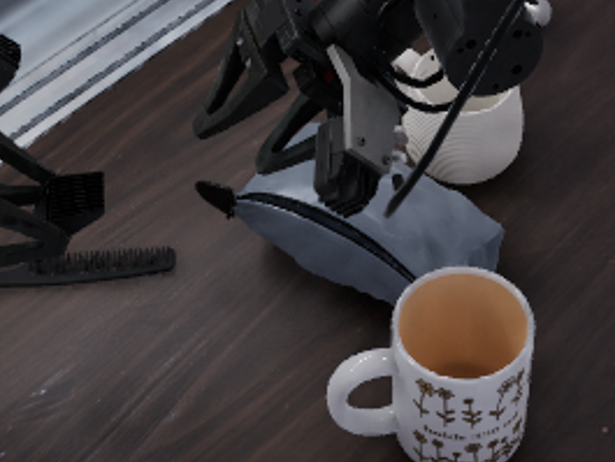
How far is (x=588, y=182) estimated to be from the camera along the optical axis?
110.7cm

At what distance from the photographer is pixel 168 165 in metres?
1.142

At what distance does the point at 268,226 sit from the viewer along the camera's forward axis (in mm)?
1024

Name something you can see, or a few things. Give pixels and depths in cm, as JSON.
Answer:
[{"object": "patterned white mug", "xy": [465, 409], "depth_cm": 89.2}, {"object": "black comb", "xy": [19, 277], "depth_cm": 107.6}]

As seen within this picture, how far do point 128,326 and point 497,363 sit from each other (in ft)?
0.854

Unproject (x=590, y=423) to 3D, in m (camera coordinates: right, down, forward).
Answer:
(0.187, 0.127, 0.979)

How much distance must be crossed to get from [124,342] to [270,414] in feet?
0.393

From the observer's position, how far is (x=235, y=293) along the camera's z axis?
1.062m

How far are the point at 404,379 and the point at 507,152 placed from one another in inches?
9.99

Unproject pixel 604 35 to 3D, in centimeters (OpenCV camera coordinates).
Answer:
(24.6, -16.1, 120.4)

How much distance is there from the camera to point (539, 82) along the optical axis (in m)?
1.175

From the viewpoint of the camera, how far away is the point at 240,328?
1043mm

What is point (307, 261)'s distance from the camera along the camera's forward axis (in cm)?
101.6

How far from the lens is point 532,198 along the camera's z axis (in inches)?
43.32
